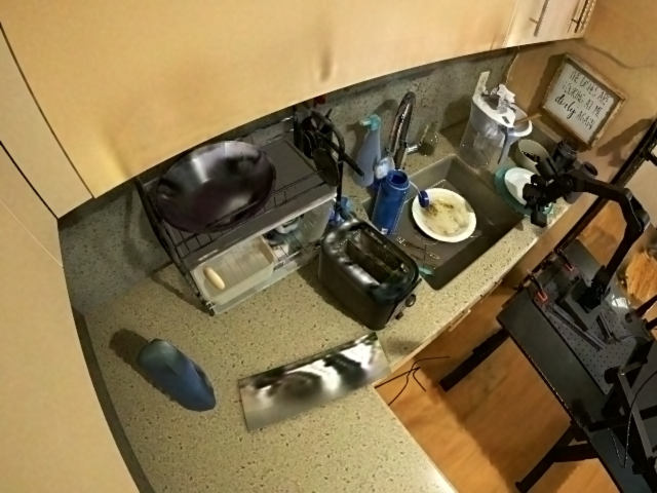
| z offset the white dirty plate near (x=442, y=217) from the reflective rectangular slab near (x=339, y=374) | 0.499 m |
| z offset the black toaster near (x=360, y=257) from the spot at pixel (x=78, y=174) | 0.501 m |
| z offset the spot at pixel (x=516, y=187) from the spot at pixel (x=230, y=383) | 0.405 m |
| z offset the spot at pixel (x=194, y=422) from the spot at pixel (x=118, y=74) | 0.453 m |
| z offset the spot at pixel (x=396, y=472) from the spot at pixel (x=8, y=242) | 0.486 m |
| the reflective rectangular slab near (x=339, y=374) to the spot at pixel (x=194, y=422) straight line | 0.392 m |
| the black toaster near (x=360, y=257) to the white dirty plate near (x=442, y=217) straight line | 0.629 m |
